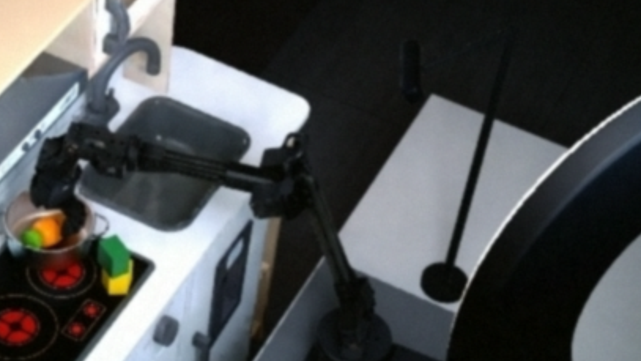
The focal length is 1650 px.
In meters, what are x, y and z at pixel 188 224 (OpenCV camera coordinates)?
(-0.183, 0.061, 2.279)

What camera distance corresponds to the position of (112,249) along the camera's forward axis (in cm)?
212.3

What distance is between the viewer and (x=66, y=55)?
2086 millimetres

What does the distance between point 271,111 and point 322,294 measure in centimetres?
29.1

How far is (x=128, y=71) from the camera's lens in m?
2.468

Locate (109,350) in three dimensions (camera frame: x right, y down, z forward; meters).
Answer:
(-0.271, 0.218, 2.110)

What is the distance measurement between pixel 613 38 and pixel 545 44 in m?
0.159

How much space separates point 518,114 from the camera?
3.382m

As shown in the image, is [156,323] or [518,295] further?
[156,323]

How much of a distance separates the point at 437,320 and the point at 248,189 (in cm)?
46.1

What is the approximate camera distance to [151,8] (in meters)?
2.188

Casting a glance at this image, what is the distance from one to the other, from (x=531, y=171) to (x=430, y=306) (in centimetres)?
35.6

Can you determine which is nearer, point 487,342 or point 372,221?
point 487,342

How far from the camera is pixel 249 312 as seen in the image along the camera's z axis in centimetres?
267.2

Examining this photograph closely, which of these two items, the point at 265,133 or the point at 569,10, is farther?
the point at 569,10

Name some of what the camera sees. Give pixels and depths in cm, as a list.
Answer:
- green block (115, 259): 211.4 cm
- tap spout (96, 89): 231.8 cm

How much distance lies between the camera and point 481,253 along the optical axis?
2491 mm

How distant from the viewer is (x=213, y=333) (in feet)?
8.142
